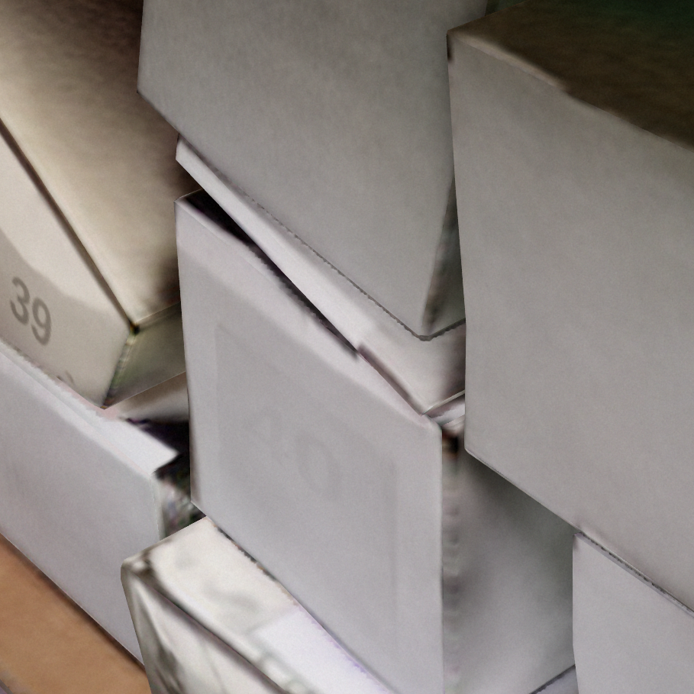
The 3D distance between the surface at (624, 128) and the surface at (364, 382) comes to 11.2 cm.
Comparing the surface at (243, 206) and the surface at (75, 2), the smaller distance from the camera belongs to the surface at (243, 206).
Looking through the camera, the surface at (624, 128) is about 24.4 cm away.
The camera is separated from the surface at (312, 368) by 35.9 cm.
